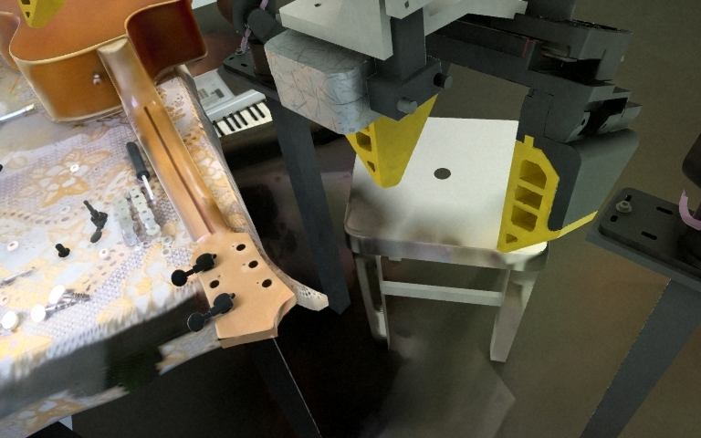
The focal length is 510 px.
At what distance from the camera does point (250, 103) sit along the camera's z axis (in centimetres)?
186.2

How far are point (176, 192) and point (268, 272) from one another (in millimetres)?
190

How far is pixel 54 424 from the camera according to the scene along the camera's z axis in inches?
27.66

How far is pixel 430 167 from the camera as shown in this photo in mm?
970

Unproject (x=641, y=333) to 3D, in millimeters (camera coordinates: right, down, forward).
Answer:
(337, 133, 592)

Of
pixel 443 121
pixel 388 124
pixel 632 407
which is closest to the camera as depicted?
pixel 388 124

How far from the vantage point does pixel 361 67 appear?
15.6cm

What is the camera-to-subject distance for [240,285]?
1.634 feet

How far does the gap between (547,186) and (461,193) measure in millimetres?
736

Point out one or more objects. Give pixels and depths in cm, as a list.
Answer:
- perforated silver metal strip (124, 212): 62.3 cm
- black handled screwdriver (135, 152): 69.0 cm
- orange acoustic guitar (93, 36): 72.6 cm

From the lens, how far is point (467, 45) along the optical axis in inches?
7.46

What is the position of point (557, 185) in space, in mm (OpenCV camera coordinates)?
(75, -12, 186)

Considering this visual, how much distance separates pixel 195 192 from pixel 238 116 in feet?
4.251

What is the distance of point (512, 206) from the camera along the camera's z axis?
0.208 m

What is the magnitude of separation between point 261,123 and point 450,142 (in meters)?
0.953

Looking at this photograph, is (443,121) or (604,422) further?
(443,121)

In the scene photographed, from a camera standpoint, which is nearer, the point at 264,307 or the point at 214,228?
the point at 264,307

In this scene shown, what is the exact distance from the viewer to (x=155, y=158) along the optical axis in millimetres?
667
